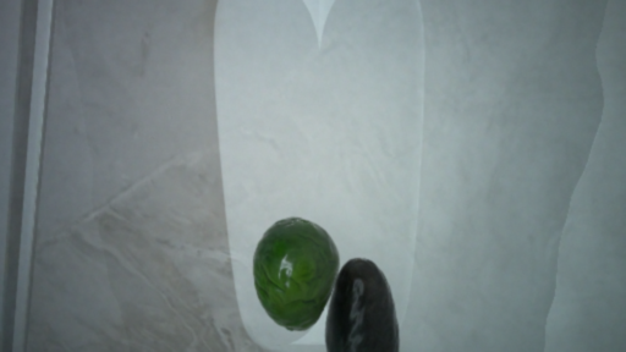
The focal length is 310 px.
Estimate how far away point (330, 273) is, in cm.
19.7
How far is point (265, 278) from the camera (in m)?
0.19
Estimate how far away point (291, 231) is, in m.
0.20
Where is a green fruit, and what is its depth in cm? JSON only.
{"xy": [294, 282], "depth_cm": 18.8}
